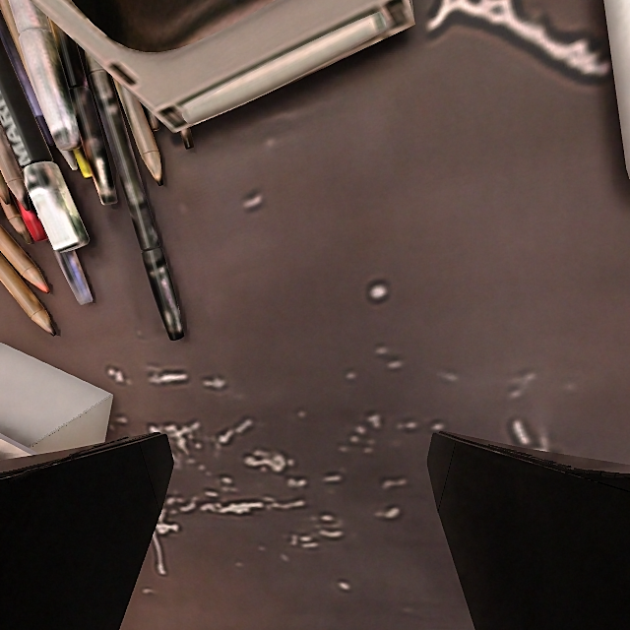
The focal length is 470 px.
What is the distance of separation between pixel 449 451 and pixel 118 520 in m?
0.069

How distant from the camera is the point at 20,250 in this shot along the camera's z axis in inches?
10.07

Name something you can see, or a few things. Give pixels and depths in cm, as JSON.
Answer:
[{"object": "white marker", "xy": [32, 47], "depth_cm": 20.8}, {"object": "red tipped pencil", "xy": [17, 260], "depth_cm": 25.3}, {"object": "black marker", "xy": [41, 176], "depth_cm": 22.2}, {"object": "dark pen", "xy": [97, 146], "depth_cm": 22.4}]

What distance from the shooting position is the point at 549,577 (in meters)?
0.065

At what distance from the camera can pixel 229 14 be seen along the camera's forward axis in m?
0.161

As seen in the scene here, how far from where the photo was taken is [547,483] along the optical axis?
0.212 ft

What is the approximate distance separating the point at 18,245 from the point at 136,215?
0.274 feet

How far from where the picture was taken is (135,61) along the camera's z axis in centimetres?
16.7

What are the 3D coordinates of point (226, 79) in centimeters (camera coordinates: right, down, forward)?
(-3.4, -9.0, 18.1)

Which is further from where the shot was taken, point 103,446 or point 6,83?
point 6,83

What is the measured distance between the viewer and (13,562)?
2.41 inches

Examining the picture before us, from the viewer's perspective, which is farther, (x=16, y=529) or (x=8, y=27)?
(x=8, y=27)

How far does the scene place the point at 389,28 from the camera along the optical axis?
6.72 inches

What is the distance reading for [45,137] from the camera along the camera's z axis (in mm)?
231

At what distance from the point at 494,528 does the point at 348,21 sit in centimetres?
16.4

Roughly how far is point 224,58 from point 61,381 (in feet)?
0.637

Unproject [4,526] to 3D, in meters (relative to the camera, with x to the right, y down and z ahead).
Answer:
(-0.039, 0.026, 0.059)

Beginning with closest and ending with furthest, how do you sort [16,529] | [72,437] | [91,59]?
[16,529] → [91,59] → [72,437]
